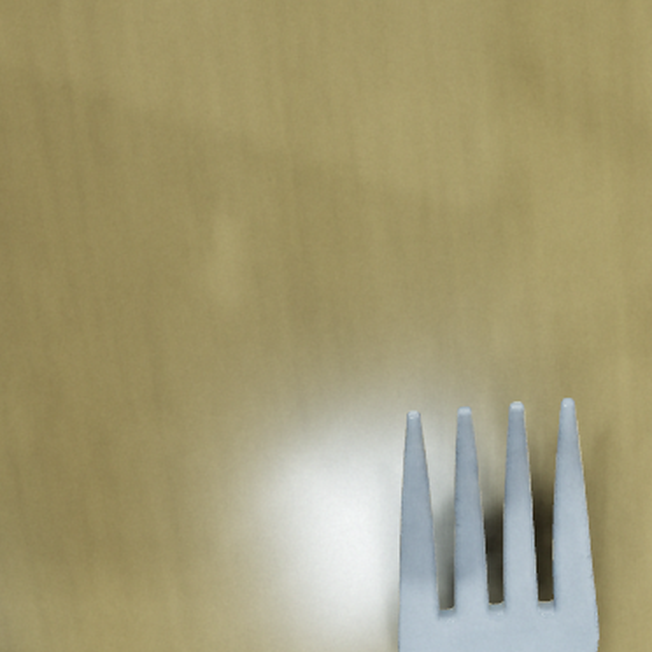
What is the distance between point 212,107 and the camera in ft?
0.49

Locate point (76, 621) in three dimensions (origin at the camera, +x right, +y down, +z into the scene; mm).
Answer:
(-32, 38, 168)

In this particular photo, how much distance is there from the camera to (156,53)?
149mm

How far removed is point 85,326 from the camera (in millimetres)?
158

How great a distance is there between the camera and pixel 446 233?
0.15 meters

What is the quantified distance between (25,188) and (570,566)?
78 mm

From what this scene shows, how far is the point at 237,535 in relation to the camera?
0.535ft

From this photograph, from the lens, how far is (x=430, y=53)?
5.76 inches

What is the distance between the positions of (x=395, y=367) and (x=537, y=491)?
0.02m

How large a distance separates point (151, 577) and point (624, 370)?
6.5cm

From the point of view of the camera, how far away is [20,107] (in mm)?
153

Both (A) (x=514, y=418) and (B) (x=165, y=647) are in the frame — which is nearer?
(A) (x=514, y=418)

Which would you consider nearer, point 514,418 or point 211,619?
point 514,418

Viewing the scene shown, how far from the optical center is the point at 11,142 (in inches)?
6.05

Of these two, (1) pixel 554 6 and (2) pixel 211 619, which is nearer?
(1) pixel 554 6

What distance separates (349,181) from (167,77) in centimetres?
2.4

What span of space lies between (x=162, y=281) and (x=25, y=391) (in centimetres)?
2.3

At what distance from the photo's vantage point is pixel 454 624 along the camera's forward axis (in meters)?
0.16

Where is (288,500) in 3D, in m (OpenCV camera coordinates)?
(-0.005, 0.022, 0.161)

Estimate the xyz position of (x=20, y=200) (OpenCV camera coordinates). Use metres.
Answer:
(-0.036, -0.015, 0.155)
